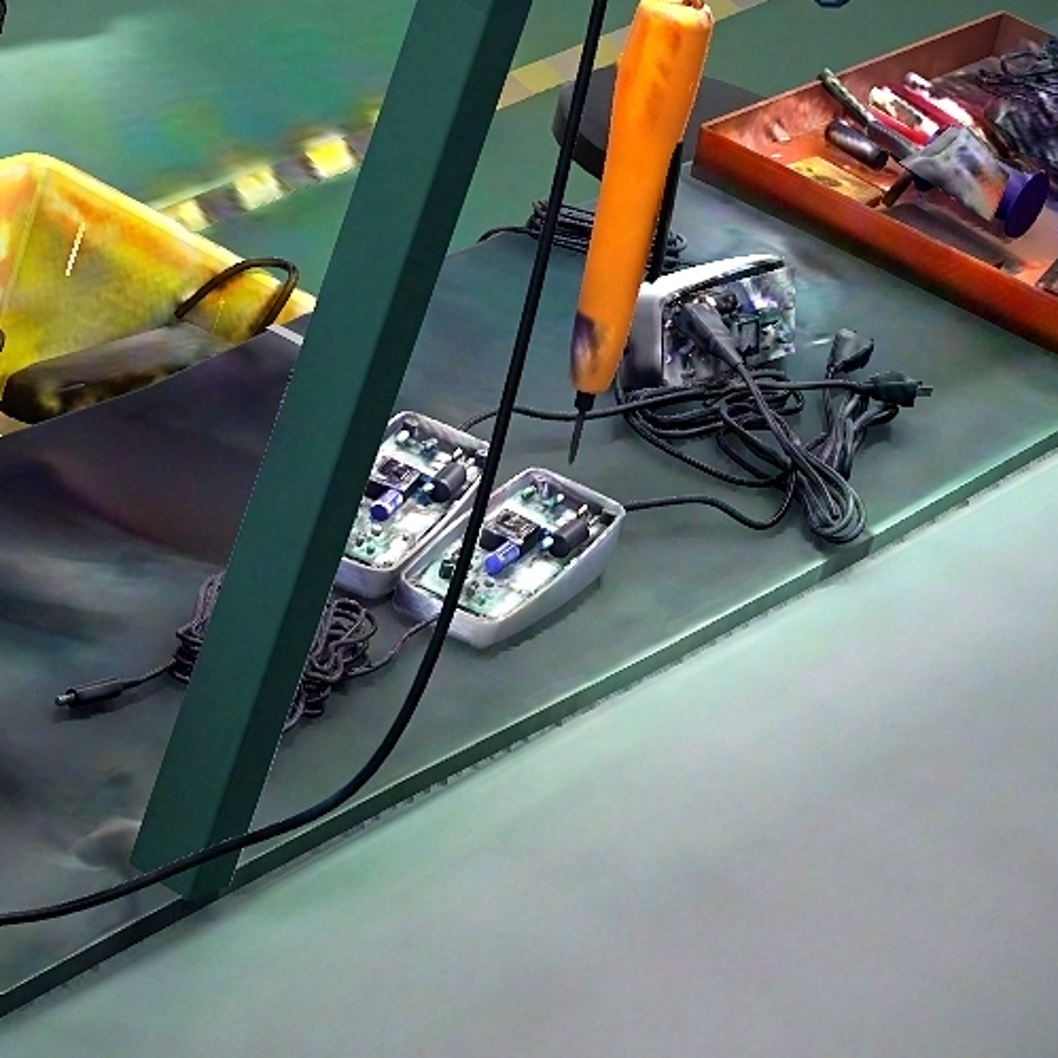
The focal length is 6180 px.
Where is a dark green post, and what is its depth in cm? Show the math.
Pixel: (327, 469)
Opposite edges: (305, 334), (406, 368)
Size in pixels = sqrt((406 - 305)**2 + (368 - 334)**2) = 107 px
True size ~ 5.4 cm
Distance = focal length * true size / size in pixels = 6180 * 5.4 / 107 = 311.9 cm
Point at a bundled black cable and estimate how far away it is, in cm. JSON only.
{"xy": [698, 323], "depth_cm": 395.7}
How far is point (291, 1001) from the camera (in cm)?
311.1
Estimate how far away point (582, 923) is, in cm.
329.7
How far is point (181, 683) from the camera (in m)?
3.37
